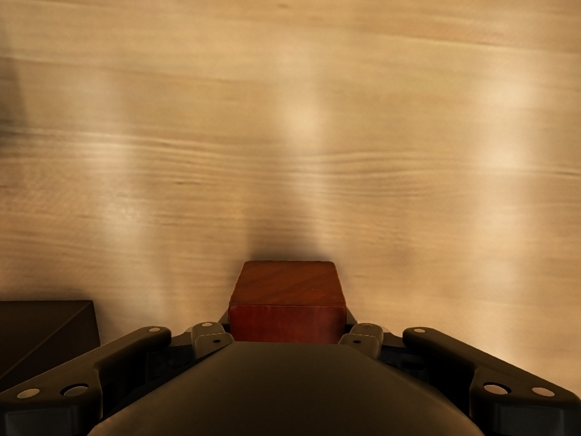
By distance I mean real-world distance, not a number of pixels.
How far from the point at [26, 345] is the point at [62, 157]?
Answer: around 4 inches
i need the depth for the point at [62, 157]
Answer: around 7 inches
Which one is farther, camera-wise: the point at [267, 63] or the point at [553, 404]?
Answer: the point at [267, 63]
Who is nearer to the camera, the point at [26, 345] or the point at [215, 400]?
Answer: the point at [215, 400]
